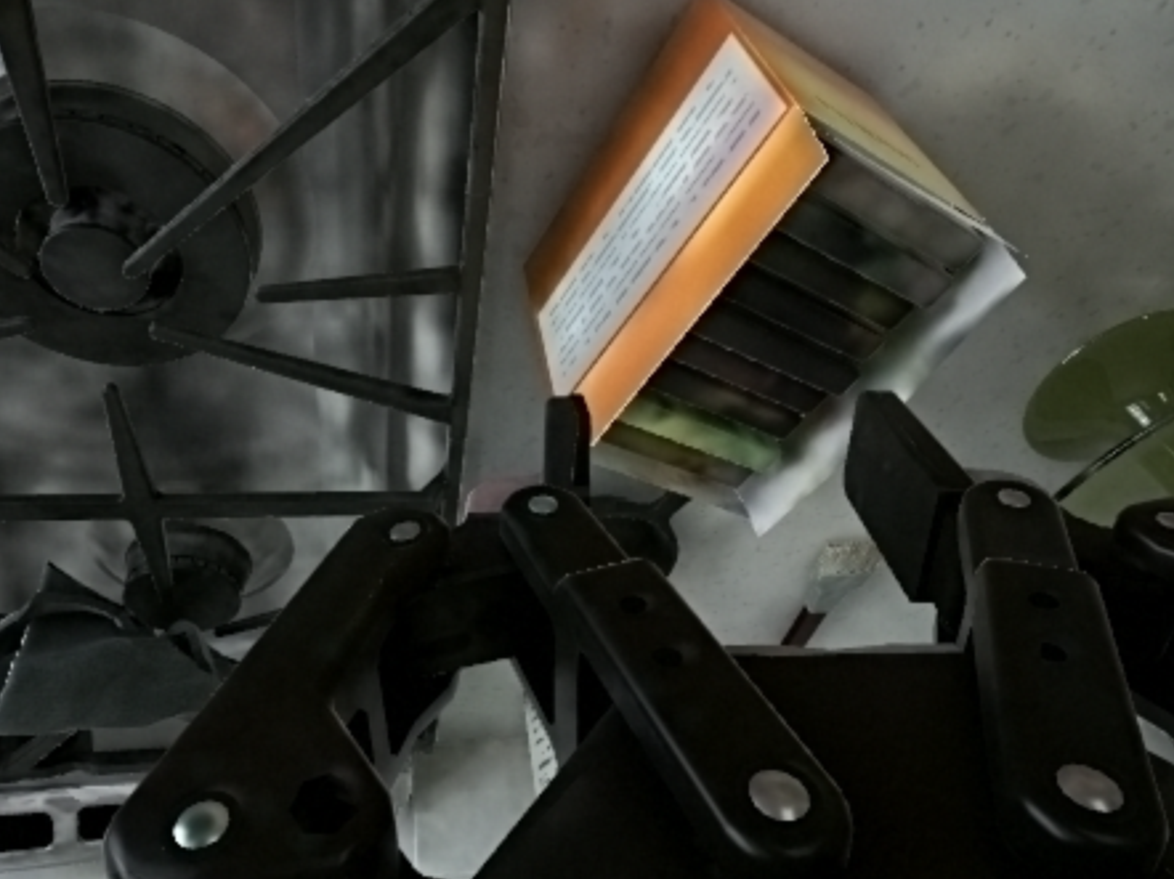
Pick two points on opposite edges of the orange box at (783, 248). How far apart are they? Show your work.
Real size ≈ 16.1 cm
Endpoints: (630, 475), (881, 106)
Apparent size = √((881 - 630)² + (475 - 106)²) = 446 px
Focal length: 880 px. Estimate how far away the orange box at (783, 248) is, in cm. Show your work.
Depth = focal length × real size / apparent size = 880 × 16.1 / 446 = 31.8 cm
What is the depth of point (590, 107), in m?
0.350
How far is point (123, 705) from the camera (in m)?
0.412
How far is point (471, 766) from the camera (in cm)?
68.5
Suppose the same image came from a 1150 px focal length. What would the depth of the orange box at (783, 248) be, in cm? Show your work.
Depth = focal length × real size / apparent size = 1150 × 16.1 / 446 = 41.5 cm
